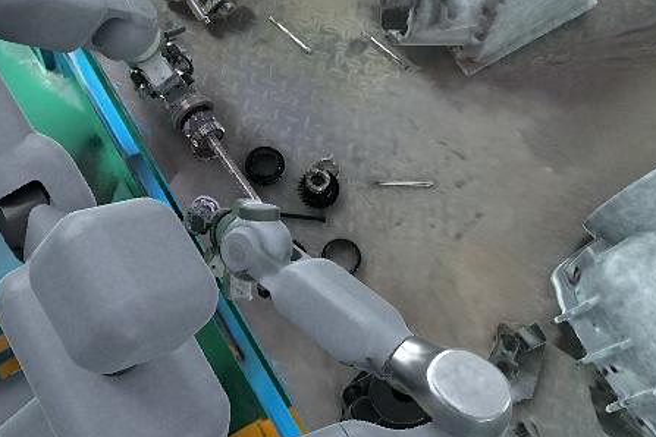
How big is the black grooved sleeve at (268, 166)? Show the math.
Actual span ≈ 6.6 cm
Edge pixels: (245, 166), (284, 166)
Span in the image = 284 − 245 = 39 px
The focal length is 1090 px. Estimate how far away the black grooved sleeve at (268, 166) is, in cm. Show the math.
Distance from the camera = focal length × actual span / span in the image = 1090 × 6.6 / 39 = 184.5 cm
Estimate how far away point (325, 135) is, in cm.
190.0
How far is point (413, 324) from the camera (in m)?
1.790
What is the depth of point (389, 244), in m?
1.836
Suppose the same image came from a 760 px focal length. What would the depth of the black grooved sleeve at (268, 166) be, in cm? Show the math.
Distance from the camera = focal length × actual span / span in the image = 760 × 6.6 / 39 = 128.6 cm
